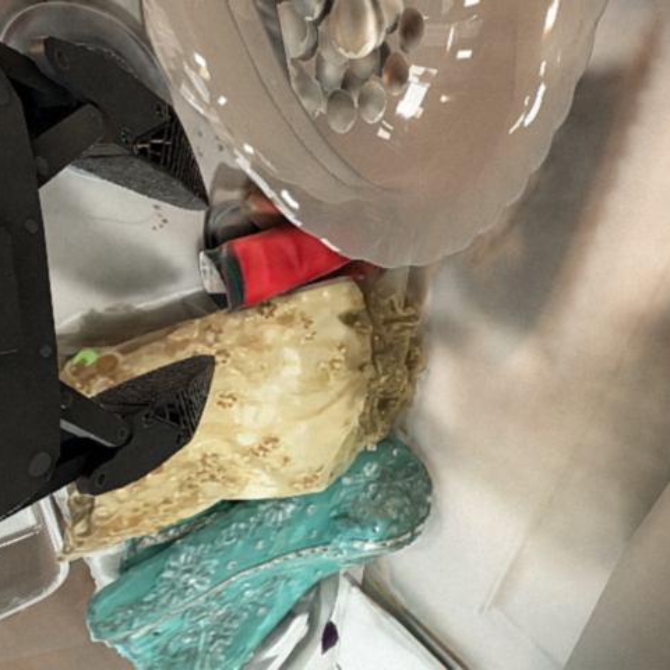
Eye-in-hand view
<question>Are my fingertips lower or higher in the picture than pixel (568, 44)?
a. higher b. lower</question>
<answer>b</answer>
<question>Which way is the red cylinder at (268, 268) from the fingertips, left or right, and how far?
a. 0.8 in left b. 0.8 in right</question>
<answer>b</answer>
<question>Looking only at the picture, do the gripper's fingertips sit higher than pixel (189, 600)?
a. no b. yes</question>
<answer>b</answer>
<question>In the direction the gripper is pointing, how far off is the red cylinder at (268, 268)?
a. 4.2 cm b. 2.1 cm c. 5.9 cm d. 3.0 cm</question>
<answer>a</answer>
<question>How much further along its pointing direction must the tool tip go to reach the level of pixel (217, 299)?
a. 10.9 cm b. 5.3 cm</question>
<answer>b</answer>
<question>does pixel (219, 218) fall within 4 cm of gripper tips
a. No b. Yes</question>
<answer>a</answer>
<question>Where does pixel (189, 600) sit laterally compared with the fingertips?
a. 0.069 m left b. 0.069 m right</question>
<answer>a</answer>
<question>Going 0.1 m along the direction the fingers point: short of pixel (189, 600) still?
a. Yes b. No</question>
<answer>b</answer>
